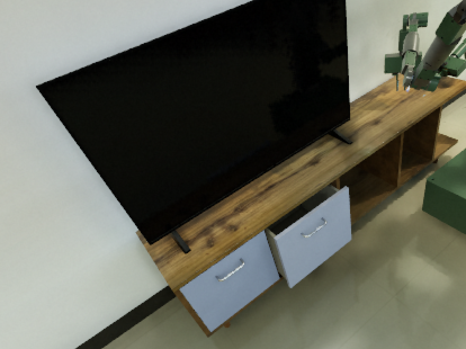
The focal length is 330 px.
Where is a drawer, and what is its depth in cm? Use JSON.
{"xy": [230, 285], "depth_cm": 120.2}
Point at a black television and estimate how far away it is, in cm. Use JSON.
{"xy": [166, 105], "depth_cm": 94.0}
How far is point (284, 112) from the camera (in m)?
1.217
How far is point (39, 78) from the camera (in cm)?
87.6
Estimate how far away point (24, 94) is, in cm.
87.2
